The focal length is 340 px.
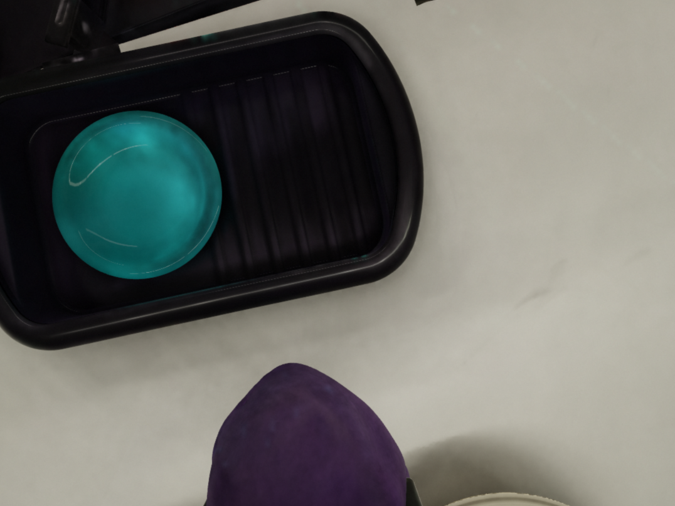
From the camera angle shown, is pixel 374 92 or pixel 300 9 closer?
pixel 374 92

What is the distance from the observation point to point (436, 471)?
0.700 ft

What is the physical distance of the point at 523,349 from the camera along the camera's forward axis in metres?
0.214

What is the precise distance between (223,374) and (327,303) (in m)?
0.078

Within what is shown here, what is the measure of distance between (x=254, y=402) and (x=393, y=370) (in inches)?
5.01

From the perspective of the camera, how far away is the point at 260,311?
0.213 m

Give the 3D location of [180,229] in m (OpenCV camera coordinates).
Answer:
(-0.095, -0.014, 0.206)

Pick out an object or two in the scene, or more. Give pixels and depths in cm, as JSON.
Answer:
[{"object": "teal plate", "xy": [127, 165], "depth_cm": 20.7}]

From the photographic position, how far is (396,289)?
0.214m

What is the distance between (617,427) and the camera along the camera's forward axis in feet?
0.703

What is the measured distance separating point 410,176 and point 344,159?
4.7 centimetres

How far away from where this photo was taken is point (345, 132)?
211 mm

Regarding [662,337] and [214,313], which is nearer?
[214,313]

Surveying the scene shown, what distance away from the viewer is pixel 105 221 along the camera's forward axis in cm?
20.6

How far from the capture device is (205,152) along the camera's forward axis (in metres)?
0.198

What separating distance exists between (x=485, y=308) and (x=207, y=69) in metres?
0.219

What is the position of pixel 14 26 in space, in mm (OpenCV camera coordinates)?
(-249, -175, 255)

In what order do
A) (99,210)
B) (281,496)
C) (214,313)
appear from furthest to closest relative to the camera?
(99,210) → (214,313) → (281,496)
